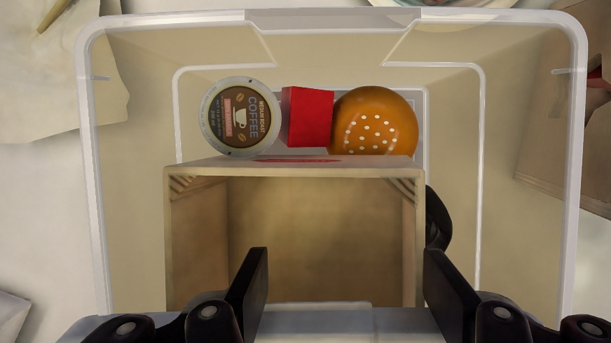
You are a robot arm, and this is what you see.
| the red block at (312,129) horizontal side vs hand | Left. |
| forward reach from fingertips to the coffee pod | 5.5 cm. |
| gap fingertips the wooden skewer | 24.4 cm. |
